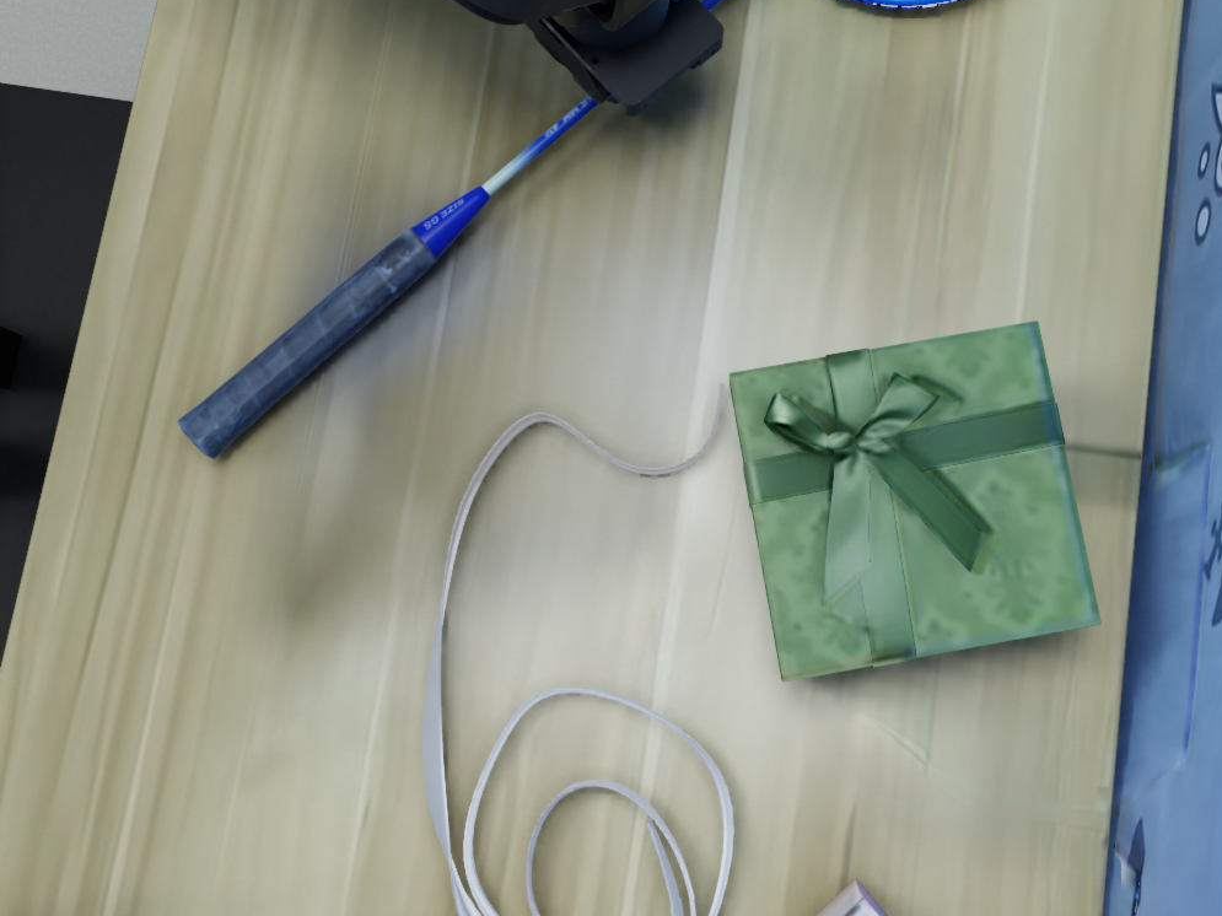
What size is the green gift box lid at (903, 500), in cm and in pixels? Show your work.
Actual size ≈ 15.5 cm
Edge pixels: (755, 528), (1069, 470)
Size in pixels = √((1069 − 755)² + (528 − 470)²) = 319 px
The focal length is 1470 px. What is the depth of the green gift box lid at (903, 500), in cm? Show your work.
Depth = focal length × actual size / size in pixels = 1470 × 15.5 / 319 = 71.4 cm
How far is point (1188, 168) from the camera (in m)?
0.82
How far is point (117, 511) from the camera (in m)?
0.80
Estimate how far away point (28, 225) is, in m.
1.33
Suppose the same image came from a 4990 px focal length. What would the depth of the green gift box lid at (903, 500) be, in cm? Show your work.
Depth = focal length × actual size / size in pixels = 4990 × 15.5 / 319 = 242.5 cm
